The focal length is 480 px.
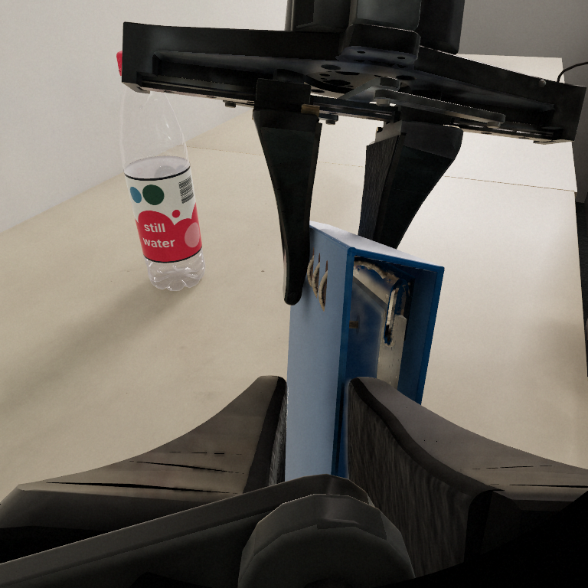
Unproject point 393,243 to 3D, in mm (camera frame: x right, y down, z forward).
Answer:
(37, -19, 176)

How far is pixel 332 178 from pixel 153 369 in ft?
1.546

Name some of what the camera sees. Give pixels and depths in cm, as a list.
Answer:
- water bottle [145,148]: 41.8 cm

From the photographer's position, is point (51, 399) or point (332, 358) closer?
point (332, 358)

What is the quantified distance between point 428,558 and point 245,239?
568mm

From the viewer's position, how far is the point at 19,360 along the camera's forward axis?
424mm

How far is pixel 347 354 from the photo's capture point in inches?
5.73

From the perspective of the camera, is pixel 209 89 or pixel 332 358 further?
pixel 209 89

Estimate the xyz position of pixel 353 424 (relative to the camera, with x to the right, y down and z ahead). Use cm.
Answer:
(1.1, 2.4, 8.9)

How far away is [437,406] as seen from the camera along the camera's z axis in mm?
368

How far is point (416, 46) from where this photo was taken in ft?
0.448

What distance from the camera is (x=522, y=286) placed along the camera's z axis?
1.637 feet

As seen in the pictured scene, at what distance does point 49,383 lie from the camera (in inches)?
15.76

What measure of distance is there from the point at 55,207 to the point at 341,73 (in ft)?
2.122

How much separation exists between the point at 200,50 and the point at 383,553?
16.7 centimetres

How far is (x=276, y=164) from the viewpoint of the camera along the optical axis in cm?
16.1

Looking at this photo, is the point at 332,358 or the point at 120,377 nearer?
the point at 332,358

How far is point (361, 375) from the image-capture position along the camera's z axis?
0.409 ft
